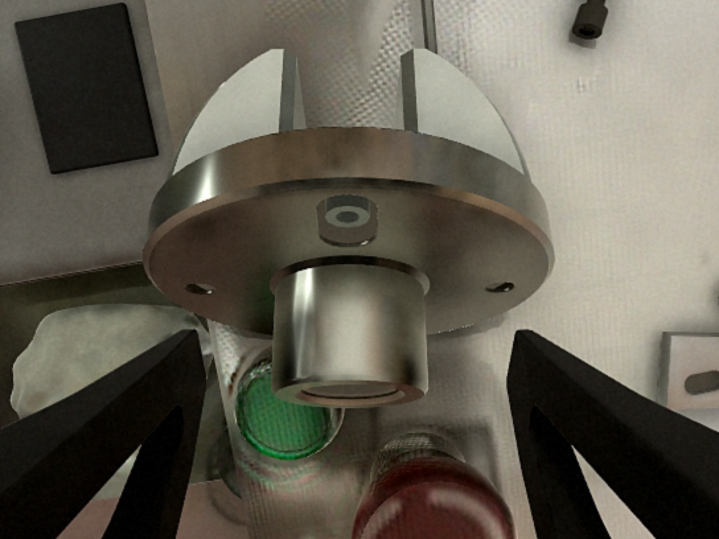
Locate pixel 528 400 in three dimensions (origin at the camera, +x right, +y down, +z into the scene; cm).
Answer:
(3.0, 2.3, 9.8)

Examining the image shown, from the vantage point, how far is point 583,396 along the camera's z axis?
7.5 cm

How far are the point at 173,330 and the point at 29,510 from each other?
2.878ft

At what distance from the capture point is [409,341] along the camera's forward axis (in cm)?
9.9

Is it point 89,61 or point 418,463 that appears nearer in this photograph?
point 418,463

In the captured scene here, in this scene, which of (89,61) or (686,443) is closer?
(686,443)

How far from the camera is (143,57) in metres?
0.73

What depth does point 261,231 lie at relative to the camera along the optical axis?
0.09 m

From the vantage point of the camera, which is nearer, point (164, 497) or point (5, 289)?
point (164, 497)

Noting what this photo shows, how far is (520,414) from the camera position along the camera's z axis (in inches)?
4.02

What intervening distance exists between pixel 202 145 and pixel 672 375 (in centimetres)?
13.7

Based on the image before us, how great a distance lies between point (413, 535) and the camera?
0.13 meters

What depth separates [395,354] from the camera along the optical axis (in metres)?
0.10

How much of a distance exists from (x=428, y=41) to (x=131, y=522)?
0.13 metres

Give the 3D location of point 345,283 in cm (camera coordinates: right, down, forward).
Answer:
(-0.2, 0.2, 9.9)

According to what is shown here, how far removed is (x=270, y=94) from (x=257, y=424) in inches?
3.30

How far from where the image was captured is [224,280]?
0.11 meters
